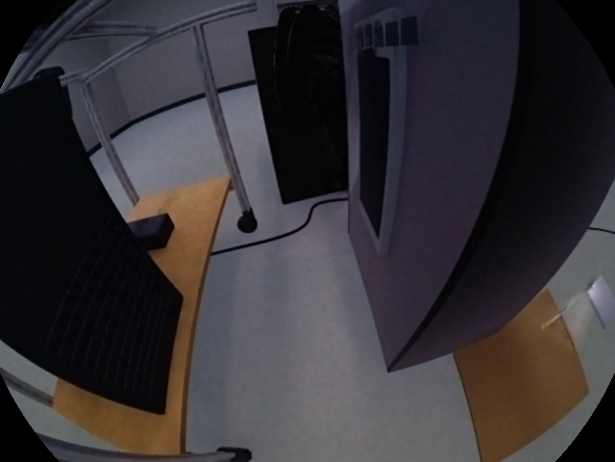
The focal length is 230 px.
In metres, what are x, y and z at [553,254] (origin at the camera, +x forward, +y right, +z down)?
(0.145, 0.257, 0.025)

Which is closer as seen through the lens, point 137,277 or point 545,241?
point 545,241

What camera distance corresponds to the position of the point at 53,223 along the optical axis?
0.094 m

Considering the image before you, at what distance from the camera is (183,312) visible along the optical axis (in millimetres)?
259

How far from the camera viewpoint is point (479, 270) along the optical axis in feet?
0.424

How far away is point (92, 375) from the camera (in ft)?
0.318

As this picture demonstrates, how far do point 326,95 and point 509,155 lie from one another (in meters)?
0.511

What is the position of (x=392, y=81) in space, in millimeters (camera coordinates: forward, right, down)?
(150, 67, -118)

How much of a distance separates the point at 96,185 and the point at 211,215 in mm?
263

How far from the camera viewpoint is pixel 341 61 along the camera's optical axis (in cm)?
42.6

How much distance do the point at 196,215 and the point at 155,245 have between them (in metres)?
0.102

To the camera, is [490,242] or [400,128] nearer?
[490,242]

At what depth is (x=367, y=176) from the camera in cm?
28.1

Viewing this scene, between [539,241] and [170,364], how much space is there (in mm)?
378

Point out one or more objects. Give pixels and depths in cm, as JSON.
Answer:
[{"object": "black jacket", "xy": [319, 37], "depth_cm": 37.8}]

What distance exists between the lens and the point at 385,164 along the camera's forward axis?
0.689 feet

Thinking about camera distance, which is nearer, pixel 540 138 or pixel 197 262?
pixel 540 138

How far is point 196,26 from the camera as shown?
26.7cm
